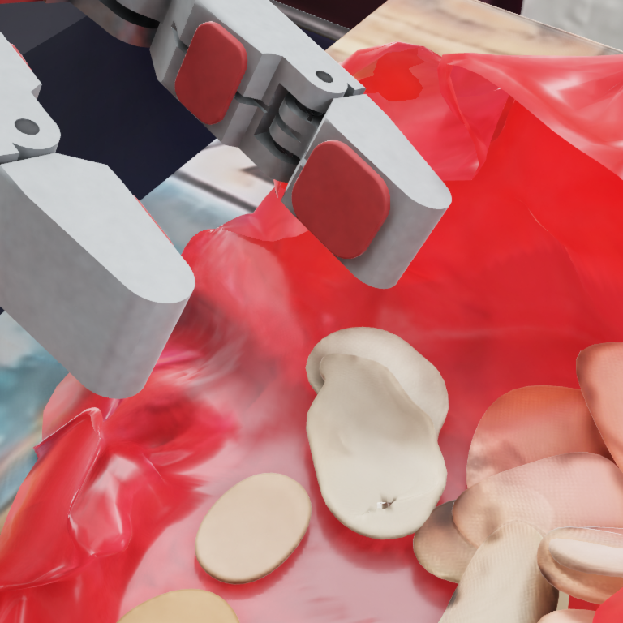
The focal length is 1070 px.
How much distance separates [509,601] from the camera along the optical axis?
0.282 m

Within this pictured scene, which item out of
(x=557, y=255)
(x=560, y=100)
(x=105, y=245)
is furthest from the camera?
(x=557, y=255)

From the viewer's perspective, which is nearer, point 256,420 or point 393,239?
point 393,239

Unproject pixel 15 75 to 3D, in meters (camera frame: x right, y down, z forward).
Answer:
(-0.073, -0.058, 0.265)

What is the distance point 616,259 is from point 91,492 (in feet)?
0.612

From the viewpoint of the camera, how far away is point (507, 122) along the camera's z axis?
35.9cm

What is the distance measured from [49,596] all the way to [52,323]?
0.089m

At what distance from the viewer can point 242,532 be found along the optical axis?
31.8 centimetres

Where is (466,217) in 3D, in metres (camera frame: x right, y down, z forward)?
(0.053, -0.032, 0.367)

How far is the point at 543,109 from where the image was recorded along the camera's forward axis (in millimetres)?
306

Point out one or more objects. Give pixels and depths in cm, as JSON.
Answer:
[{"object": "heaped slice", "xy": [571, 551], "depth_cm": 27.4}, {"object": "small pale slice", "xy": [230, 528], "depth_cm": 31.9}, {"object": "food slice", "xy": [391, 448], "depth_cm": 33.3}]

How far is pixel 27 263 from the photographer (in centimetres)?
24.8

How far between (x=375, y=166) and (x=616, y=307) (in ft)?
0.377

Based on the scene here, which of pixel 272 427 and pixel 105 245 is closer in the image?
pixel 105 245

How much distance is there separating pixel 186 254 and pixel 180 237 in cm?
1.2

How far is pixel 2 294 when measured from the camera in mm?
257

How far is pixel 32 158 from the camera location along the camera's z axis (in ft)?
0.815

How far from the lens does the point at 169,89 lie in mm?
354
